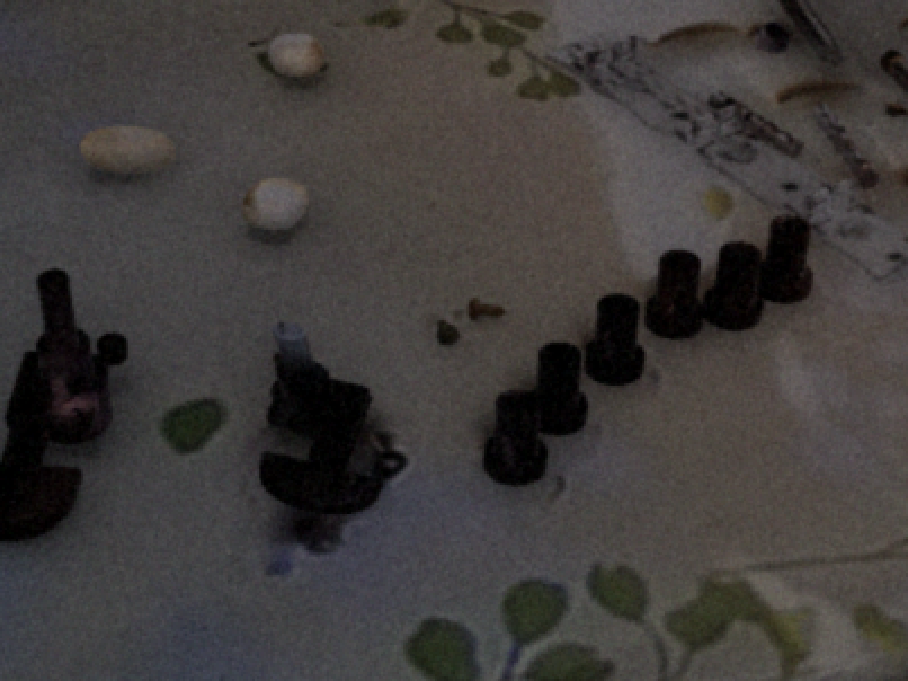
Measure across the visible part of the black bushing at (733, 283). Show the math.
Real size ≈ 1.7 cm
Edges: (733, 241), (733, 331)
Size in the image = 331 − 241 = 90 px
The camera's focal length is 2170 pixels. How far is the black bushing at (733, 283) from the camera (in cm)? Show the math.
Depth = focal length × real size / size in the image = 2170 × 1.7 / 90 = 41.0 cm
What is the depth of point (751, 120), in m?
0.458
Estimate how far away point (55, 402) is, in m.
0.379
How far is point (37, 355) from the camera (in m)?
0.388
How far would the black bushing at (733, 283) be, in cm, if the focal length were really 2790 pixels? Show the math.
Depth = focal length × real size / size in the image = 2790 × 1.7 / 90 = 52.7 cm
